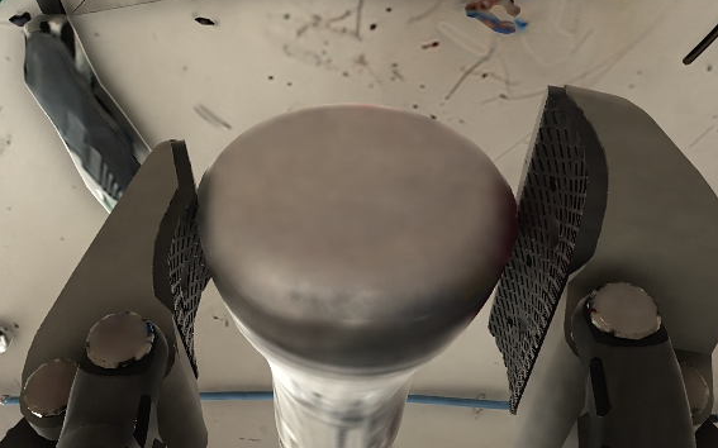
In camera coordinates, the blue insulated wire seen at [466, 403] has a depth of 30.7 cm.
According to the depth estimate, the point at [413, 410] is 31.9 cm from the camera.
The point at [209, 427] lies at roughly 32.9 cm from the camera.
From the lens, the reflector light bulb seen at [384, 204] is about 11.0 cm away.
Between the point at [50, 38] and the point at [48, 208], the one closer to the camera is the point at [50, 38].
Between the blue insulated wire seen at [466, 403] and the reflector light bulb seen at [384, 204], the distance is 21.8 cm.
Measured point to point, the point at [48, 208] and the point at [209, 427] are 12.9 cm apart.
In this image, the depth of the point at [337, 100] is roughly 24.2 cm.
